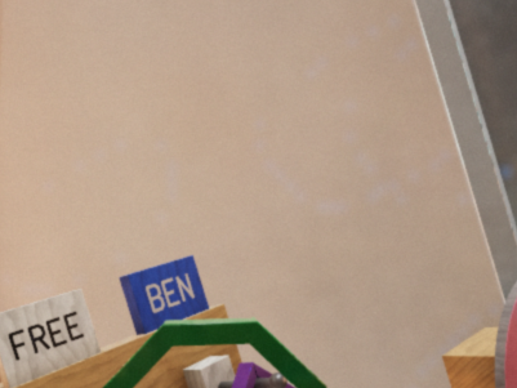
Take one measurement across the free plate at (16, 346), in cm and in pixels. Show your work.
Real span ≈ 3.2 cm
Edges: (31, 303), (52, 371)
Apparent span = √((52 - 31)² + (371 - 303)²) = 71 px
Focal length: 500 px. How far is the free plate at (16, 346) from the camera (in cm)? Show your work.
Distance = focal length × real span / apparent span = 500 × 3.2 / 71 = 22.5 cm
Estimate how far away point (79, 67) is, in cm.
53.1
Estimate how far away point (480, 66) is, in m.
1.119
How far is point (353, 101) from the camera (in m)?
0.399
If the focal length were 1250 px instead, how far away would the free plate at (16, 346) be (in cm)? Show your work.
Distance = focal length × real span / apparent span = 1250 × 3.2 / 71 = 56.3 cm
